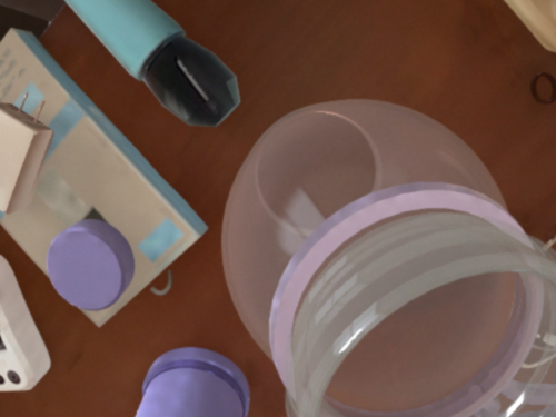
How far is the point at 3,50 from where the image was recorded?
0.208 metres

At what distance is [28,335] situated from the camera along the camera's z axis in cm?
25.8

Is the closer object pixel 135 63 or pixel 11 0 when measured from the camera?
pixel 135 63

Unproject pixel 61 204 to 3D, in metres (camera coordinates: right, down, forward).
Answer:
(-0.127, -0.003, 0.229)

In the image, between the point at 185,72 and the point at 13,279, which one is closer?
the point at 185,72

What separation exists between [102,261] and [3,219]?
8.2cm

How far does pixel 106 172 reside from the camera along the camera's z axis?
22.5cm

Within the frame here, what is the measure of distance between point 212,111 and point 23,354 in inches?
8.16

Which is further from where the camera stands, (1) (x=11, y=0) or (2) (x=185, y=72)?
(1) (x=11, y=0)

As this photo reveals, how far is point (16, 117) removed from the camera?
19.7 cm

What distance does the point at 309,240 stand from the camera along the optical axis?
0.065 meters

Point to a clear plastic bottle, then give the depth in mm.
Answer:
(457, 407), 71 mm

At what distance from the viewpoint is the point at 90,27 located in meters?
0.199

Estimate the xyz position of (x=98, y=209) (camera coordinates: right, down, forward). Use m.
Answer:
(-0.103, 0.001, 0.230)

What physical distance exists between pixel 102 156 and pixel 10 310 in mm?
132

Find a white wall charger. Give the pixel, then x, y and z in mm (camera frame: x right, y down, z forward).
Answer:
(17, 167), at (-140, -22, 199)

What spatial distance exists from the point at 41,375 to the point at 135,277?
0.121m

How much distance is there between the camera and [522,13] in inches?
8.87

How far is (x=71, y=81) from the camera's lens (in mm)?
232

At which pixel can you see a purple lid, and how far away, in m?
[83,249], 0.216 m
